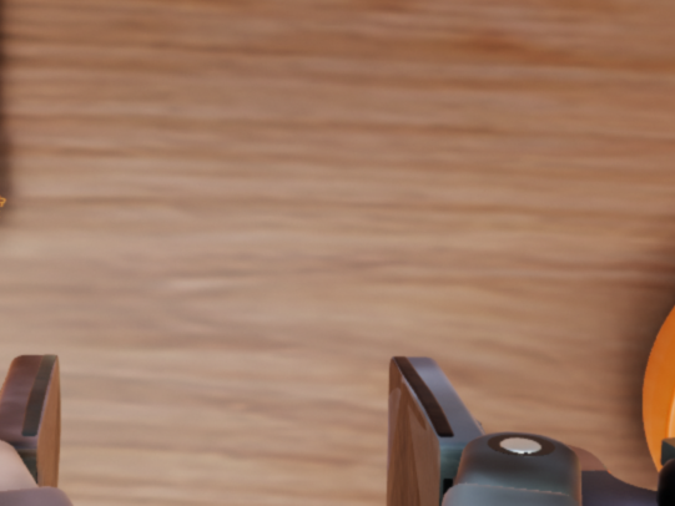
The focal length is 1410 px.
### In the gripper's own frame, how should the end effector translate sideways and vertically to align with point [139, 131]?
left 1.3 cm; up 2.5 cm

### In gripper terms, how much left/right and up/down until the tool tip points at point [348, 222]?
right 3.7 cm; up 0.2 cm

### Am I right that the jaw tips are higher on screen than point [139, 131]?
no

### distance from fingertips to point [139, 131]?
14.8 cm

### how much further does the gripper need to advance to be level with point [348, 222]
14.8 cm

